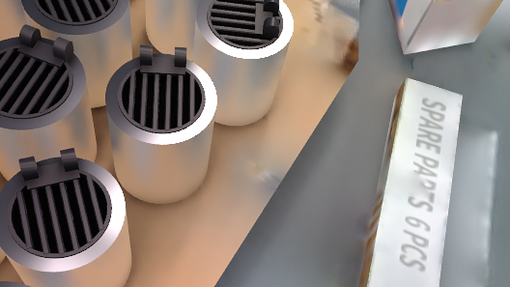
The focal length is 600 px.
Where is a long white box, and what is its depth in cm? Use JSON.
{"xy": [413, 267], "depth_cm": 58.9}
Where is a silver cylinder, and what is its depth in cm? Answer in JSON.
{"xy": [49, 243], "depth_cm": 39.6}
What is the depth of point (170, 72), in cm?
47.2
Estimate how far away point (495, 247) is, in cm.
66.6
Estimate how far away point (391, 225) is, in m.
0.61
